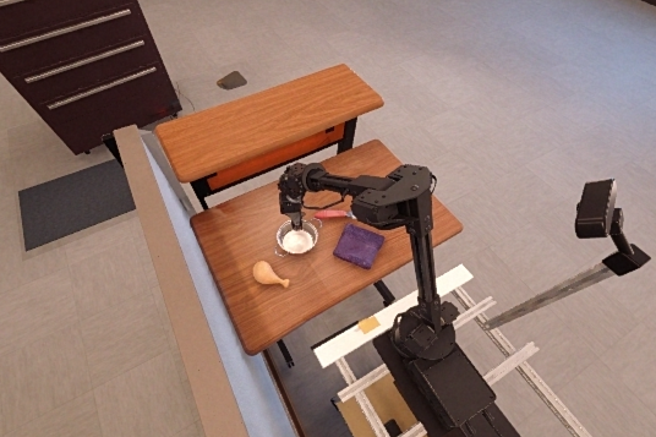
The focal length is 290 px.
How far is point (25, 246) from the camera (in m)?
1.41
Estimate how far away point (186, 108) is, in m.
1.93
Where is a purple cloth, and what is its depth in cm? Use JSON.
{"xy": [362, 245], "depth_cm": 70.7}
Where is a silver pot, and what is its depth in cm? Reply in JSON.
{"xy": [301, 247], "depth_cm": 71.7}
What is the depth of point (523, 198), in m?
1.60
